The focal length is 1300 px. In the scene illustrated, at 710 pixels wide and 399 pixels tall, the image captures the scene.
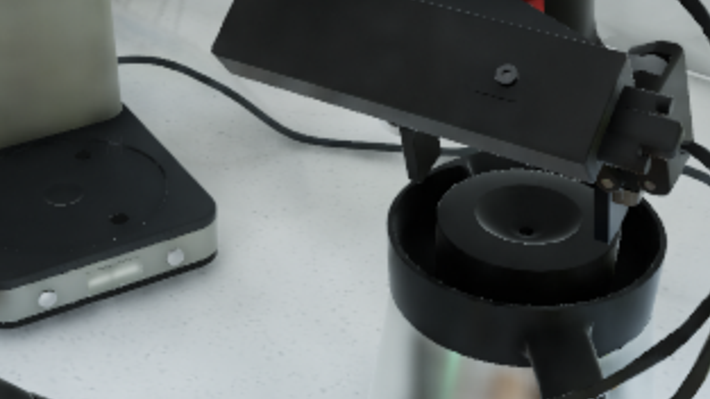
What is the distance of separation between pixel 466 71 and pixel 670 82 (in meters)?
0.114

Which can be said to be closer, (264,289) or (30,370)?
(30,370)

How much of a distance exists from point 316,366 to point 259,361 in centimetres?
3.6

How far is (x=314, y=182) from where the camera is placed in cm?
98.3

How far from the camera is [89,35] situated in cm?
93.5

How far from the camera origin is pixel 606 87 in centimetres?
39.0

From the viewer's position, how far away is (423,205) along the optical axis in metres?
0.664

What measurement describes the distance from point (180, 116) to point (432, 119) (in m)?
0.682

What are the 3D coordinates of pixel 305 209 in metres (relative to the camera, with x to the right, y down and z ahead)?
(-0.037, 0.007, 0.951)

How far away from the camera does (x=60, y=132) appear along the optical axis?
37.82 inches

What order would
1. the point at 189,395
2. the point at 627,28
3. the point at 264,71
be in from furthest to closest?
the point at 627,28
the point at 189,395
the point at 264,71

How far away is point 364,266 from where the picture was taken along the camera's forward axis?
89.3 centimetres

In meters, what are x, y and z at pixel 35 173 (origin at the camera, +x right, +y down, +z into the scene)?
(-0.228, -0.019, 0.916)

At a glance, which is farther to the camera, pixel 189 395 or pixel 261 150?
pixel 261 150

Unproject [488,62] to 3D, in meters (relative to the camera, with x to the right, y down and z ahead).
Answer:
(0.042, -0.043, 0.405)

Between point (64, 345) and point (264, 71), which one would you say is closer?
point (264, 71)

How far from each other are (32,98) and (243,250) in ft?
0.633

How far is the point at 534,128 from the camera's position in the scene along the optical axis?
39.3 cm

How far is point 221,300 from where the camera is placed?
85.9 centimetres

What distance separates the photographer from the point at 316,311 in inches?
33.46

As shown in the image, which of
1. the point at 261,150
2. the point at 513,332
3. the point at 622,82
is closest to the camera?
the point at 622,82

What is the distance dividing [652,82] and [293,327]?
0.406m

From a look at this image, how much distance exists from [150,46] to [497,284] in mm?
659
